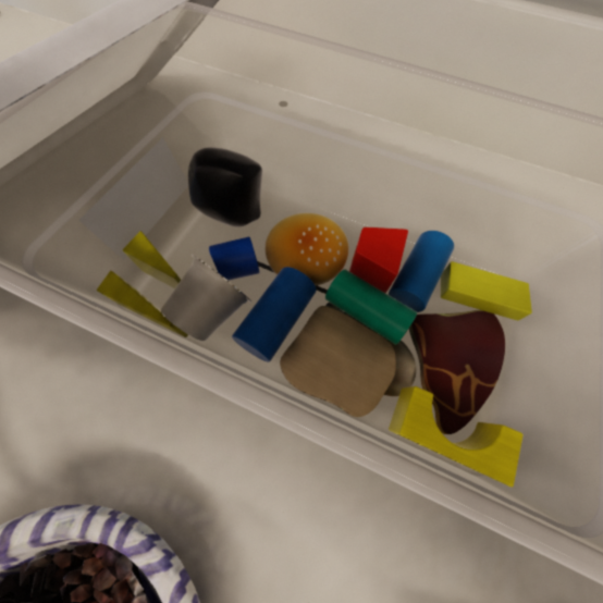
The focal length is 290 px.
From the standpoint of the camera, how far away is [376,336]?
0.671 ft

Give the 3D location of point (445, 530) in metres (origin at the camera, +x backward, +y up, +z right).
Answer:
(-0.169, -0.136, 0.086)

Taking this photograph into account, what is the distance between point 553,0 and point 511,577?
1.305 feet

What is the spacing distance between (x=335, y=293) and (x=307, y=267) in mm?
34

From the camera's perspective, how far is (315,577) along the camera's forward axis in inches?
6.35

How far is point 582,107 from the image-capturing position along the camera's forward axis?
243 mm

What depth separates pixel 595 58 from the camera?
0.22 m

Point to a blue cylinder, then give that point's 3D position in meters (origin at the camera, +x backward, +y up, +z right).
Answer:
[409,285], at (-0.202, 0.011, 0.077)

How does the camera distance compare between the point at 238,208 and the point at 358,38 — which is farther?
the point at 358,38

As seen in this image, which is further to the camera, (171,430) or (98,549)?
(171,430)

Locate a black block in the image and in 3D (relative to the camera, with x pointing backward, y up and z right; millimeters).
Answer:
(218, 175), at (-210, 91, -59)

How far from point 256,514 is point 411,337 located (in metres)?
0.15

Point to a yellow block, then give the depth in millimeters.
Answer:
[492, 457], 155 millimeters

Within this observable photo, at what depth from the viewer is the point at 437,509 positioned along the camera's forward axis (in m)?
0.17

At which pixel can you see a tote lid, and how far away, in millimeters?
(142, 11), 162 millimeters

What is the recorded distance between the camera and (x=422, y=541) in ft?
0.55

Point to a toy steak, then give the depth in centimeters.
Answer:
(465, 374), 19.5 centimeters

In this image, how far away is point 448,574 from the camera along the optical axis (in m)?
0.16

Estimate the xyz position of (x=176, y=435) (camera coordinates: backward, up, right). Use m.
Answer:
(-0.191, -0.087, -0.080)

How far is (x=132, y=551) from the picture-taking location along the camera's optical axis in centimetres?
13.7

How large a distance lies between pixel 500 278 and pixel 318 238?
0.465ft

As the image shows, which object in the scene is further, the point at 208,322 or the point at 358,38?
the point at 358,38
